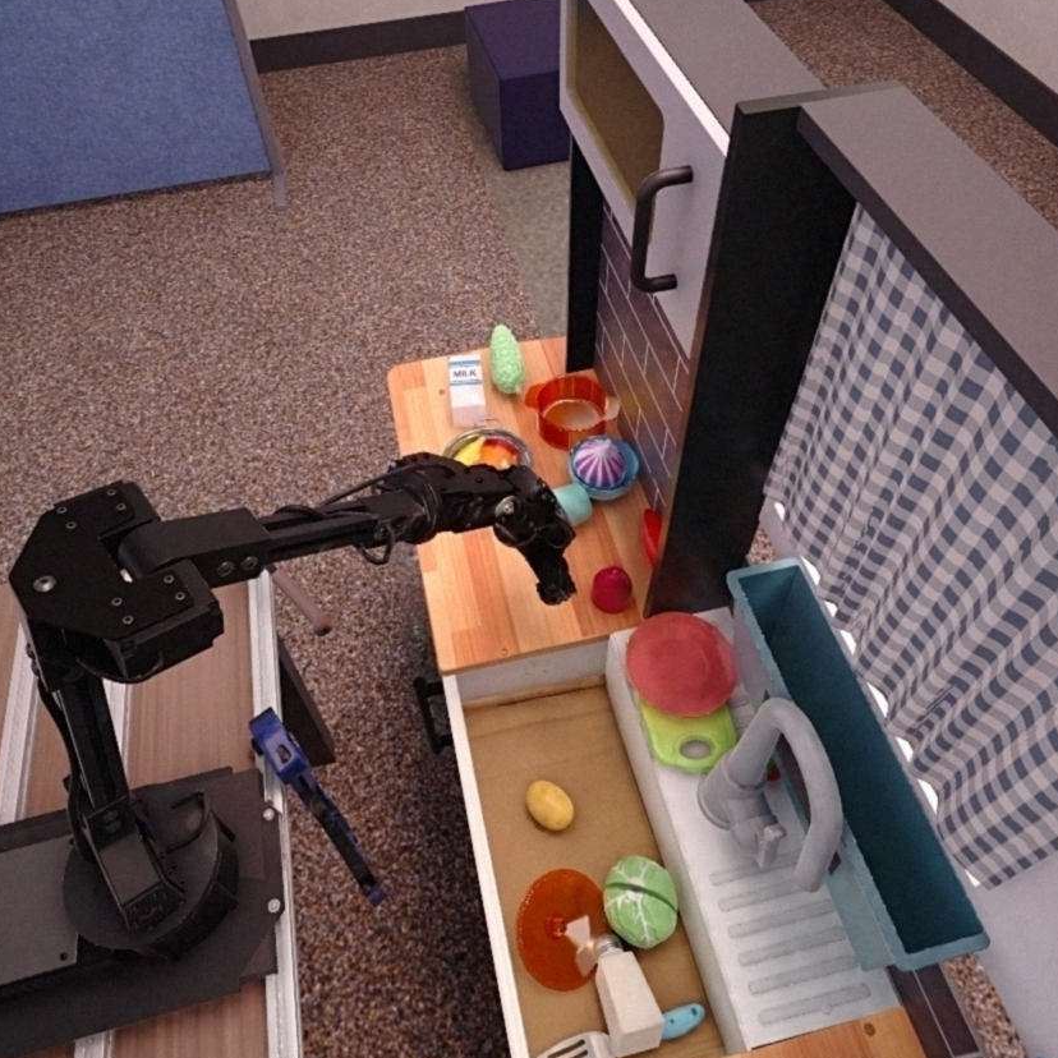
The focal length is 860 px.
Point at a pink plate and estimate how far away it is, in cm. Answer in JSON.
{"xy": [693, 663], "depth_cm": 76.1}
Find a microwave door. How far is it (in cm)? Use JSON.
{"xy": [634, 155], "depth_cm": 59.1}
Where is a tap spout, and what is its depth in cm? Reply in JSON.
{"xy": [777, 713], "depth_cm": 53.3}
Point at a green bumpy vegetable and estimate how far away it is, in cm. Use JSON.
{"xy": [509, 377], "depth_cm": 96.8}
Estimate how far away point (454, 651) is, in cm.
79.3
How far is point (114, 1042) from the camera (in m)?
0.607
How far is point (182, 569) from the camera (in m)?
0.414
